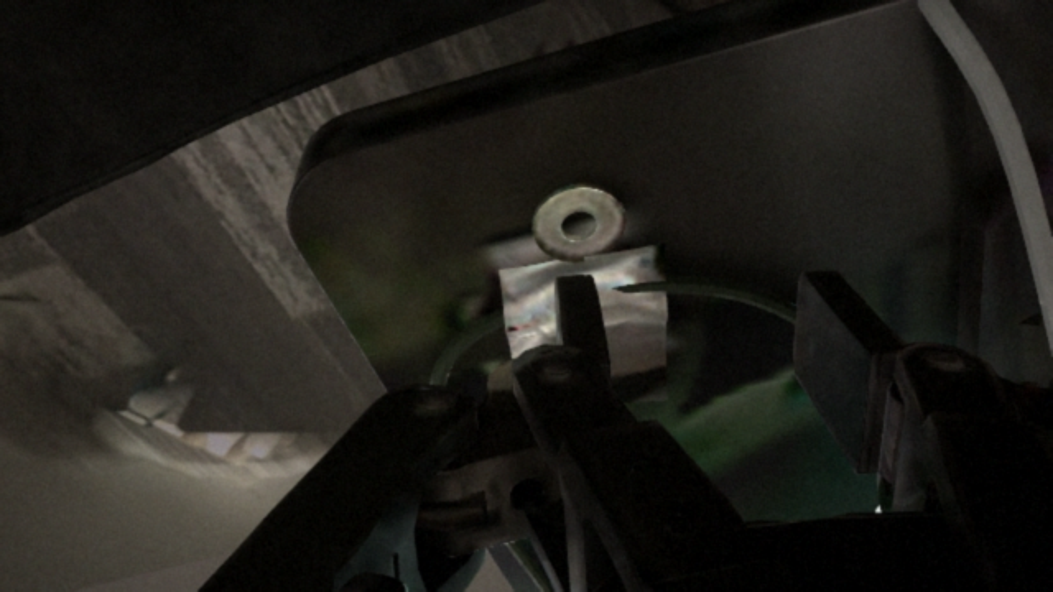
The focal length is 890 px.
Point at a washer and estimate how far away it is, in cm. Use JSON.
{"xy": [607, 227], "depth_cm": 20.2}
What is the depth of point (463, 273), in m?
0.215
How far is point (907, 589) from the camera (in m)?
0.089
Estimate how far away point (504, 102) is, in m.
0.186
